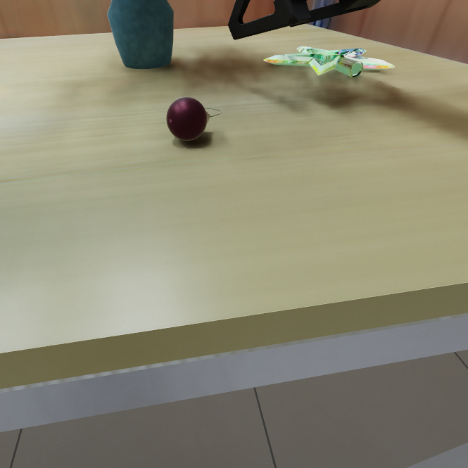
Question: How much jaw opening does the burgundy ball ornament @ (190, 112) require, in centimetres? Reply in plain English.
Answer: Approximately 2.6 cm.

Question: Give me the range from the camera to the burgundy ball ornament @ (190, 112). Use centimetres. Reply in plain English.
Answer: It's 17.7 cm away.

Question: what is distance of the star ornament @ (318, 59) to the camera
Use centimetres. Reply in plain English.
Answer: It's roughly 33.4 cm from the lens.

